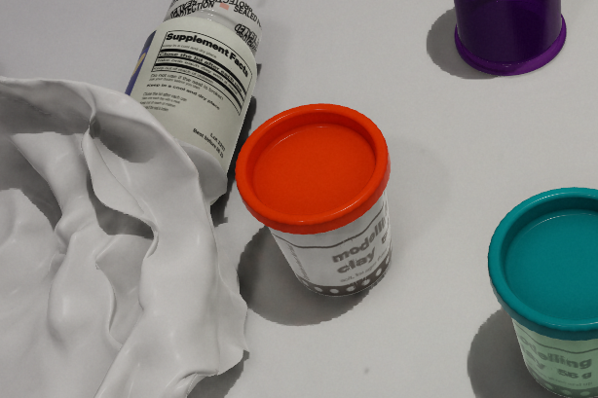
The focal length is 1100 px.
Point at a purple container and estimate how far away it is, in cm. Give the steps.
Location: (528, 30)
Opposite edges: (455, 18), (560, 9)
Size in the image = √((560 − 455)² + (18 − 9)²) = 105 px
True size ≈ 4.1 cm
Distance from the camera = focal length × true size / size in the image = 1100 × 4.1 / 105 = 43.0 cm
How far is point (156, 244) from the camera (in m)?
0.378
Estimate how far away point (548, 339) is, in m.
0.321
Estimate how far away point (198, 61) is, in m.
0.413
